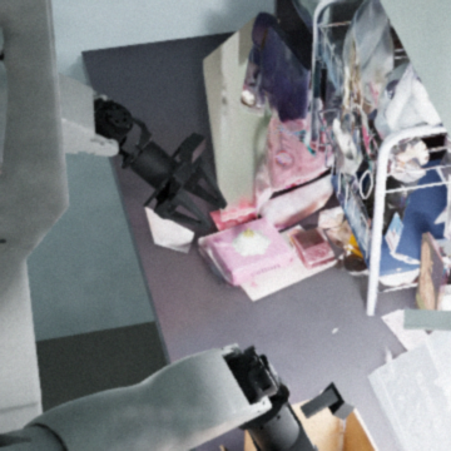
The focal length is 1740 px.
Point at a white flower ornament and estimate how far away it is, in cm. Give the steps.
Position in the image: (244, 238)
Opposite edges: (240, 233), (261, 254)
Span in the image = √((261 - 240)² + (254 - 233)²) = 30 px
Actual span ≈ 4.9 cm
Distance from the camera = focal length × actual span / span in the image = 1740 × 4.9 / 30 = 284.2 cm
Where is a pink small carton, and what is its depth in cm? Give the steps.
Position in the image: (274, 258)
Opposite edges: (209, 265), (284, 240)
Span in the image = √((284 - 209)² + (265 - 240)²) = 79 px
Actual span ≈ 12.9 cm
Distance from the camera = focal length × actual span / span in the image = 1740 × 12.9 / 79 = 284.1 cm
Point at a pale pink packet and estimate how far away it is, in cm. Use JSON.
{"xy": [302, 202], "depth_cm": 292.9}
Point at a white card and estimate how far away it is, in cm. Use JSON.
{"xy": [165, 231], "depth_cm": 287.7}
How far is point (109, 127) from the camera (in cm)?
269.0
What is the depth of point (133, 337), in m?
3.717
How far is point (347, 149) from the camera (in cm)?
264.3
